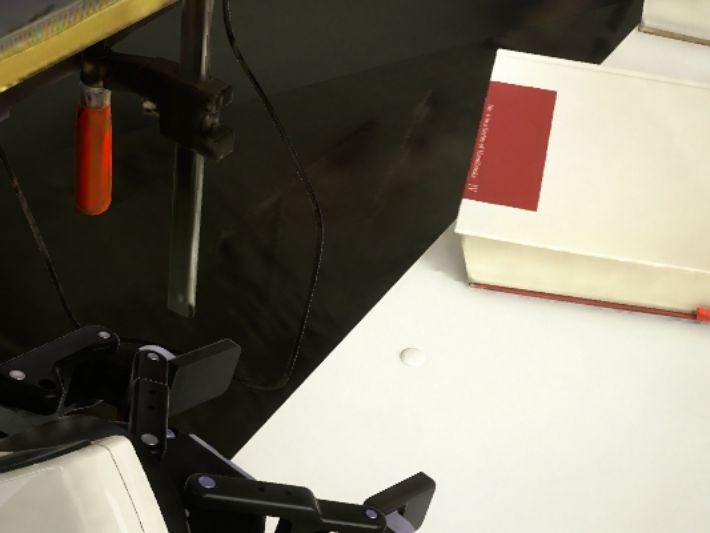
Q: Measure how far the spot at pixel (x=115, y=400) and the white book located at (x=657, y=180) are from each other.
A) 44 centimeters
B) 25 centimeters
A: A
Q: What distance is the spot at pixel (x=465, y=392) from the camera at?
A) 82 centimeters
B) 163 centimeters
A: A
Q: checking depth order, the spot at pixel (x=191, y=403) or the white book located at (x=657, y=180) nearer the camera?
A) the spot at pixel (x=191, y=403)
B) the white book located at (x=657, y=180)
A: A
Q: In this image, which is closer: the spot at pixel (x=653, y=41) or the spot at pixel (x=666, y=207)?
A) the spot at pixel (x=666, y=207)
B) the spot at pixel (x=653, y=41)
A: A
Q: How much is the distance from the spot at pixel (x=666, y=207) to the spot at pixel (x=445, y=515)?
A) 37 centimeters
B) 24 centimeters
A: B
Q: What's the range from the camera to the spot at pixel (x=115, y=400)?
A) 98 centimeters
B) 55 centimeters
A: B
Q: What's the camera depth reading for the spot at pixel (x=445, y=515)?
A) 106 centimeters
B) 75 centimeters
C) 150 centimeters
D) 53 centimeters
A: B
